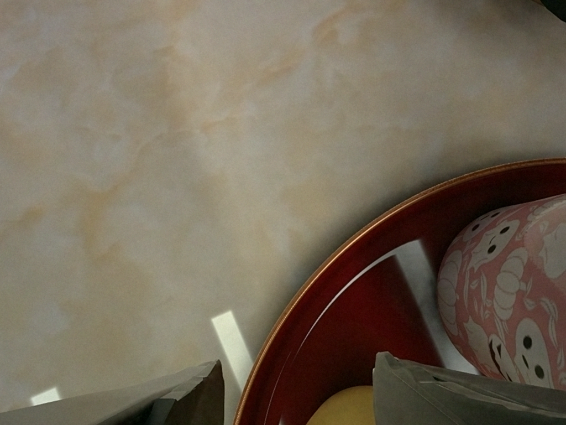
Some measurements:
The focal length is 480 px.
**how far is the spot at pixel (459, 275) in front of gripper along the direction its pointing
A: 15.5 centimetres
B: 9.3 centimetres
C: 25.8 centimetres**
B: 9.3 centimetres

**Would you need to slide right to line up with the spot at pixel (459, 275)?
A: No
B: Yes**
B: Yes

**For the next grasp on the spot at pixel (147, 274), shift left or shift right?
A: left
B: right**
A: left

**What about the spot at pixel (27, 4), within 12 centimetres of the jaw tips?
A: No
B: Yes**
A: No

